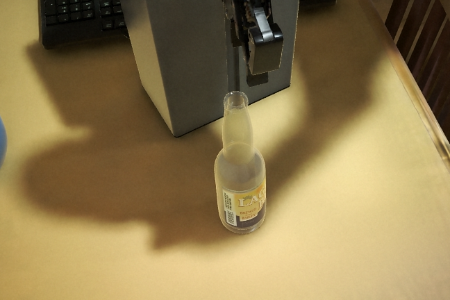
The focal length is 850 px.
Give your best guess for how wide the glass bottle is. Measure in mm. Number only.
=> 58
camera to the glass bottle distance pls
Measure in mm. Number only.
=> 1000
